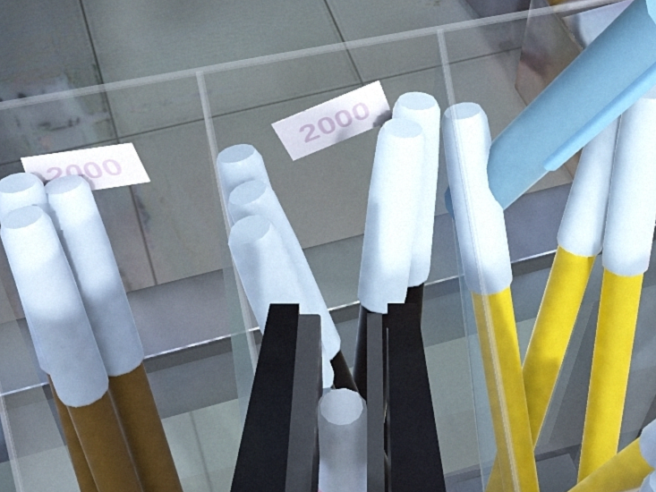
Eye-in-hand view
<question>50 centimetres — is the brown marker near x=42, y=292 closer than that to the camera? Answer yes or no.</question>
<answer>Yes</answer>
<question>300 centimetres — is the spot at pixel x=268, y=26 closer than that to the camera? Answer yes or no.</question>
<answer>Yes</answer>
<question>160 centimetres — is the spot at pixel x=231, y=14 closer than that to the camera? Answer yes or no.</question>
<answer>No</answer>
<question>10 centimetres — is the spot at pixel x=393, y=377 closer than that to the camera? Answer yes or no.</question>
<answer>No</answer>
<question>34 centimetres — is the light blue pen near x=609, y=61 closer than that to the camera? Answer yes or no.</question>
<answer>Yes</answer>
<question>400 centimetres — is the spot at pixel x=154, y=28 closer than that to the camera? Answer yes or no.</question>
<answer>Yes</answer>
